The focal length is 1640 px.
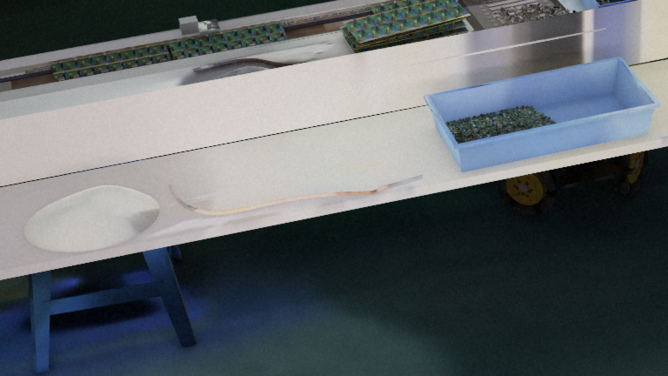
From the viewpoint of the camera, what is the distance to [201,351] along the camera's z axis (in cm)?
378.9

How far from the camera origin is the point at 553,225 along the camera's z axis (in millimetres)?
4089

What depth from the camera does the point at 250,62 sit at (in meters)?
3.367

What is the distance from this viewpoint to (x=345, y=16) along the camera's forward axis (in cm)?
354.6

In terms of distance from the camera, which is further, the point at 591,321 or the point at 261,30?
the point at 591,321

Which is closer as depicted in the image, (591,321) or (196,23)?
(196,23)

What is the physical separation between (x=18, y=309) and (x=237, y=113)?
1.010 meters

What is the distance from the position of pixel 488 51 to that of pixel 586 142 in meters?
0.297

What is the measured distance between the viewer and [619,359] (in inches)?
143.67

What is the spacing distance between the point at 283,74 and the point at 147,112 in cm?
27.8

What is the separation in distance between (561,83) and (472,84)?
0.603 feet

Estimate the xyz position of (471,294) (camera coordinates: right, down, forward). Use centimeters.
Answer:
(32.7, 25.3, 388.4)

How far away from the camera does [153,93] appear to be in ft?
10.513

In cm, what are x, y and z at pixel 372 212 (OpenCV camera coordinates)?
(9.9, 6.4, 419.9)

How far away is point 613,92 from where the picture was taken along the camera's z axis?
131.78 inches

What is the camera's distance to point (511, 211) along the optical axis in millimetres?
4153

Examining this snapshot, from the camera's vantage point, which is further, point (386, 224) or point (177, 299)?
point (386, 224)
